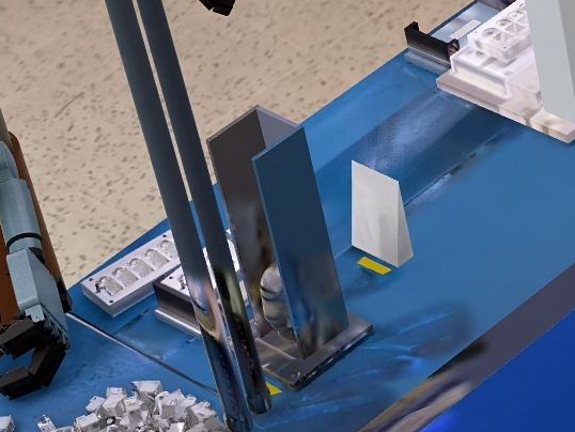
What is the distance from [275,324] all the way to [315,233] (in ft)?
0.465

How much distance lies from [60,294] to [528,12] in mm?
736

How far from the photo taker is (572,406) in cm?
333.9

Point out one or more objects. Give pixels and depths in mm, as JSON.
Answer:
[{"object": "grey metal stand", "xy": [282, 216], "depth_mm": 3393}]

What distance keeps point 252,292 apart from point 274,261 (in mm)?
48

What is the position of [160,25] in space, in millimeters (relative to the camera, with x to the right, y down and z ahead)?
(-143, -216, 3122)

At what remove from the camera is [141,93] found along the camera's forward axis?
313.2 cm

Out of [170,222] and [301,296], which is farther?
[301,296]

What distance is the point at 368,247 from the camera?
3673 mm

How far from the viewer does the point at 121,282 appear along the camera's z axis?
3.707 metres

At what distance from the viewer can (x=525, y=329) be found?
3481mm

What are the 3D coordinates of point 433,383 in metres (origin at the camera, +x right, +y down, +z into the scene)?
(0.182, 0.208, 3.435)

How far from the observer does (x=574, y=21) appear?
3.697m

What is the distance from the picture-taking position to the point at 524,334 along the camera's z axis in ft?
11.400

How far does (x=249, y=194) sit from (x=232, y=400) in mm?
261

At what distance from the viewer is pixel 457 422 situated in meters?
3.358
